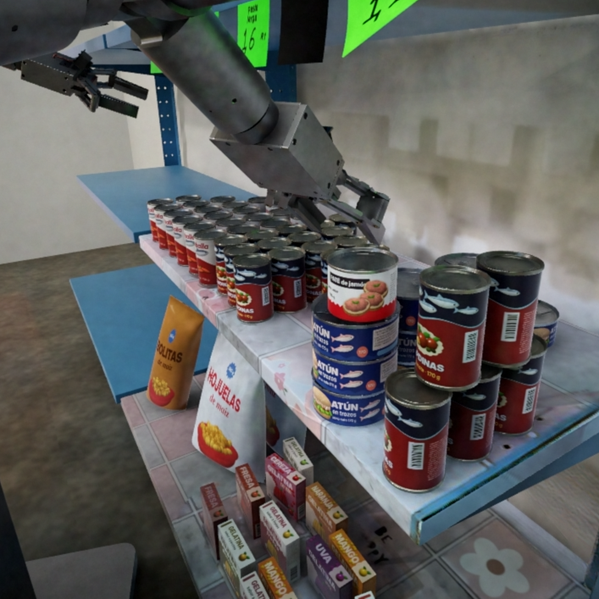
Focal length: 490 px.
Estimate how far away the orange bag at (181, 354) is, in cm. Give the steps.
True size ≈ 8.8 cm
Opposite edges: (156, 349), (197, 358)
Size in the image = √((197 − 156)² + (358 − 349)²) = 42 px
Depth = focal length × true size / size in the image = 490 × 8.8 / 42 = 102.7 cm
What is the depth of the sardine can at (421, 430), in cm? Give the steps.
True size ≈ 5.1 cm
Opposite edges: (384, 430), (448, 431)
Size in the image = √((448 − 384)² + (431 − 430)²) = 64 px
Depth = focal length × true size / size in the image = 490 × 5.1 / 64 = 39.0 cm
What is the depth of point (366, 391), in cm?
47.0
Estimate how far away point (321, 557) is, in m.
0.711
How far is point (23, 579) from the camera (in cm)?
75.9
